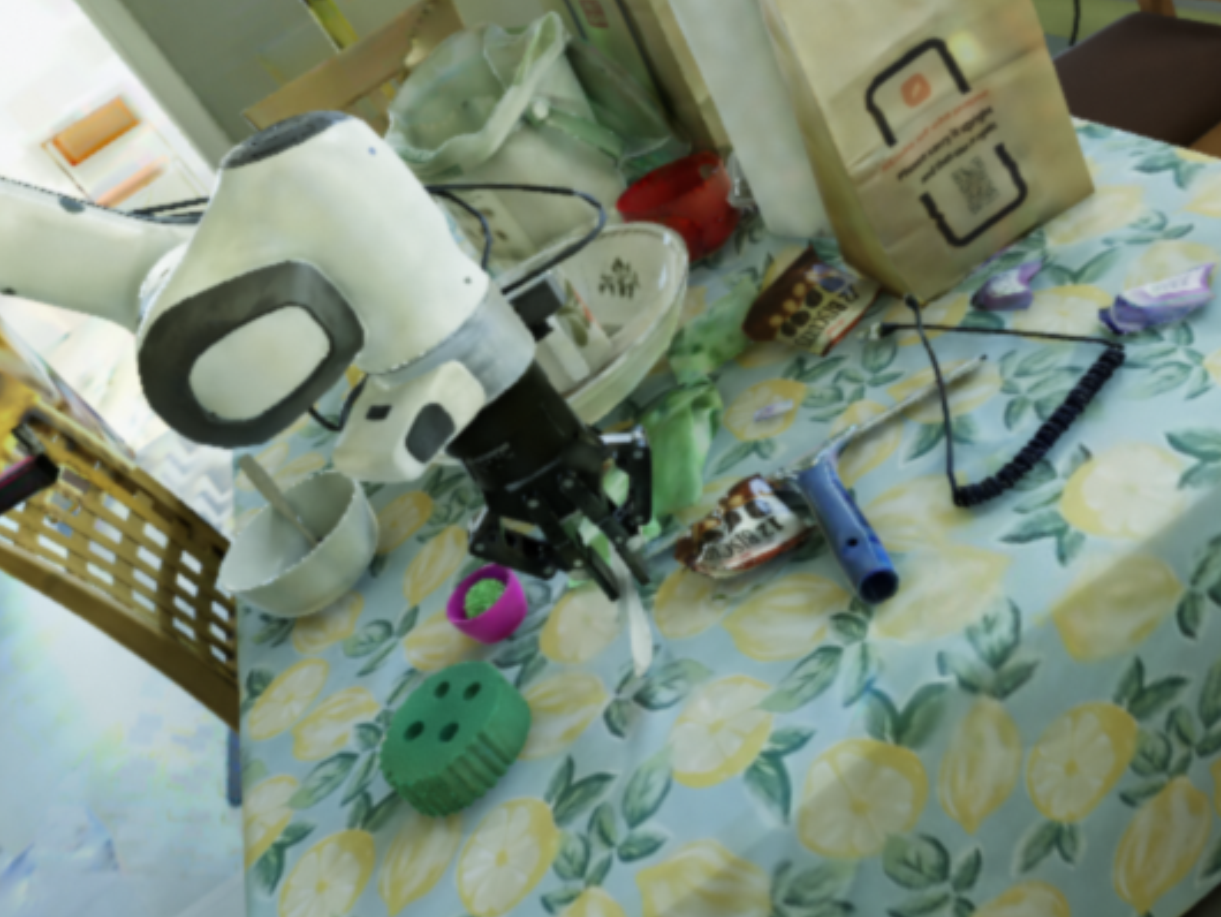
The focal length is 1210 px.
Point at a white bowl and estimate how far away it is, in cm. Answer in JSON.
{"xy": [268, 542], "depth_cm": 113.2}
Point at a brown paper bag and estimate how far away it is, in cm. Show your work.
Location: (876, 102)
Edge pixels: (795, 116), (1043, 35)
Size in the image = sqrt((1043 - 795)**2 + (116 - 35)**2) = 261 px
Actual size ~ 19.4 cm
Depth = focal length * actual size / size in the image = 1210 * 19.4 / 261 = 89.9 cm
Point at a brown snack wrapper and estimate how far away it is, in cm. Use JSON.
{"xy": [754, 514], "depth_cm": 82.7}
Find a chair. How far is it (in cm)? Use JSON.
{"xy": [1178, 104], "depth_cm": 153.8}
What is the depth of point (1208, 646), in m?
0.734
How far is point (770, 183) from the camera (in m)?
1.096
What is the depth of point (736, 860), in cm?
66.6
